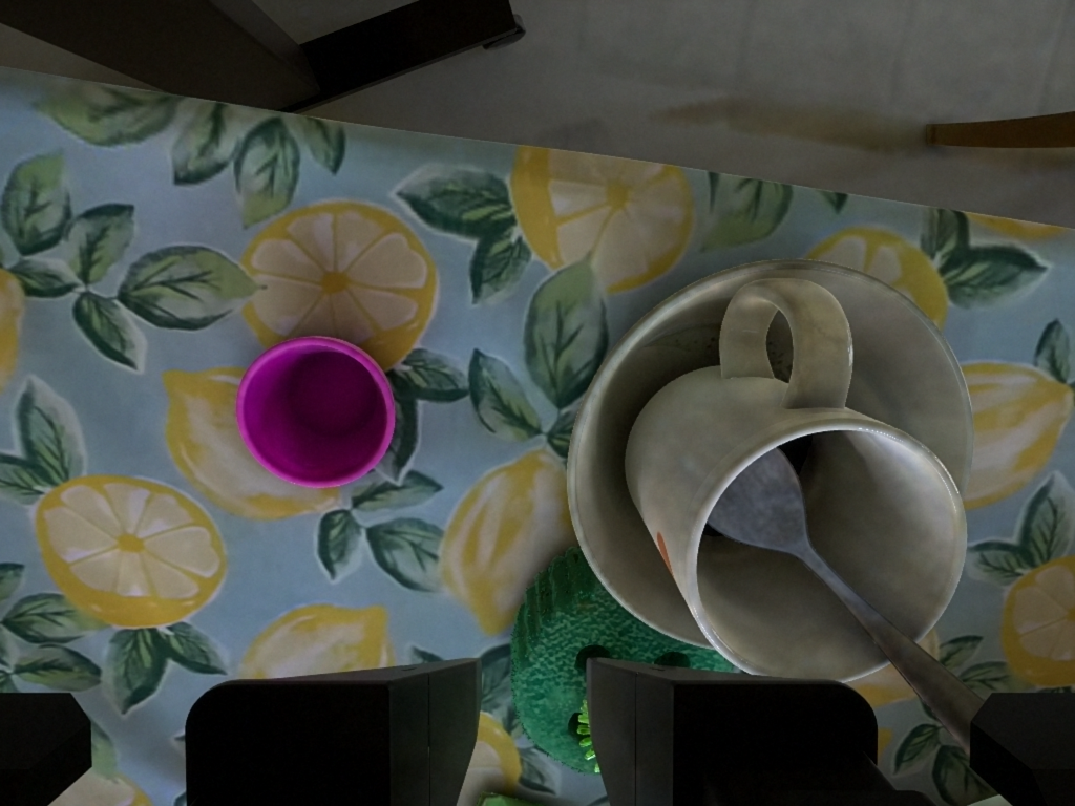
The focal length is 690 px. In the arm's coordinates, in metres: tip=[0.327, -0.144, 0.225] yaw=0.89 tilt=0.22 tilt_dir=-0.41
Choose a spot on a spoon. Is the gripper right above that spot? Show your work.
Spoon: pixel (755, 514)
Where the gripper would land: (516, 473)
Error right in the picture ≈ 0.086 m
Error up in the picture ≈ 0.002 m
Picture right, in the arm's axes = (cos(yaw), sin(yaw)) = (cos(0.89), sin(0.89)) = (0.629, 0.777)
Picture up, in the arm's axes = (-sin(yaw), cos(yaw)) = (-0.777, 0.629)
Move = error right × picture right + error up × picture up = 0.086 × (0.629, 0.777) + 0.002 × (-0.777, 0.629) = (0.053, 0.068) m
New position = tip + move = (0.327, -0.144) + (0.053, 0.068) = (0.380, -0.076) m
Distance to move = √(0.053² + 0.068²) = 0.086 m
Lined up (within 0.02 m)? 0.086 ≥ 0.02, so no
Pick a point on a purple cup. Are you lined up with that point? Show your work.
Purple cup: pixel (327, 389)
Where the gripper would land: (516, 473)
Error right in the picture ≈ -0.079 m
Error up in the picture ≈ 0.039 m
Picture right, in the arm's axes = (cos(yaw), sin(yaw)) = (cos(0.89), sin(0.89)) = (0.629, 0.777)
Picture up, in the arm's axes = (-sin(yaw), cos(yaw)) = (-0.777, 0.629)
Move = error right × picture right + error up × picture up = -0.079 × (0.629, 0.777) + 0.039 × (-0.777, 0.629) = (-0.080, -0.037) m
New position = tip + move = (0.327, -0.144) + (-0.080, -0.037) = (0.247, -0.181) m
Distance to move = √((-0.080)² + (-0.037)²) = 0.088 m
Lined up (within 0.02 m)? 0.088 ≥ 0.02, so no
